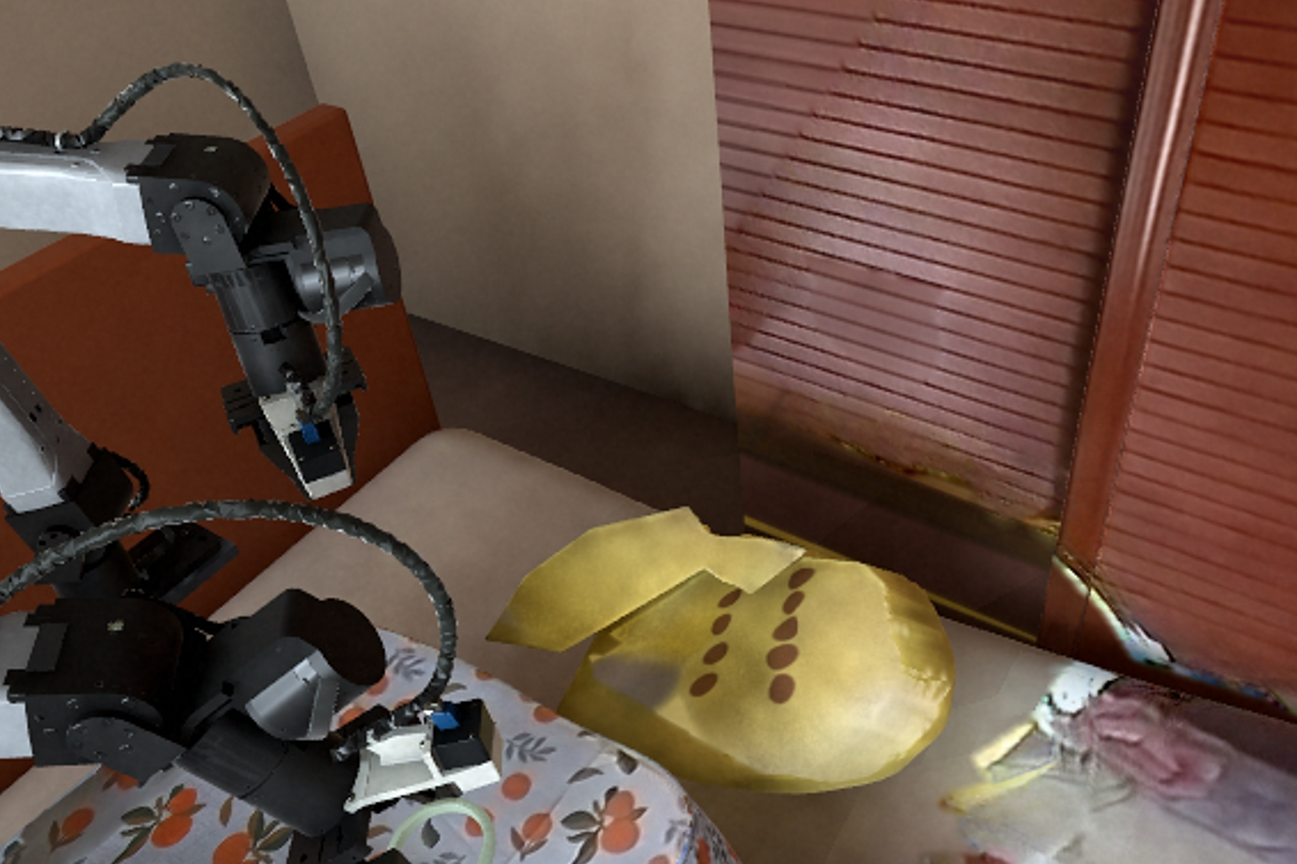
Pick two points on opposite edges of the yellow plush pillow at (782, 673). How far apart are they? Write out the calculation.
Actual size ≈ 41.1 cm
Edge pixels: (516, 589), (945, 725)
Apparent size = √((945 − 516)² + (725 − 589)²) = 450 px
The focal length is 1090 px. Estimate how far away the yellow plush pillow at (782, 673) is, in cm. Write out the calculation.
Distance from the camera = focal length × actual size ÷ apparent size = 1090 × 41.1 ÷ 450 = 99.6 cm
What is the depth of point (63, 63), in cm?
201.6
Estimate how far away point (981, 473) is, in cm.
121.1
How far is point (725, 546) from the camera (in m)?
1.003
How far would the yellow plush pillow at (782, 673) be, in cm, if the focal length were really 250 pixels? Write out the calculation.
Distance from the camera = focal length × actual size ÷ apparent size = 250 × 41.1 ÷ 450 = 22.8 cm
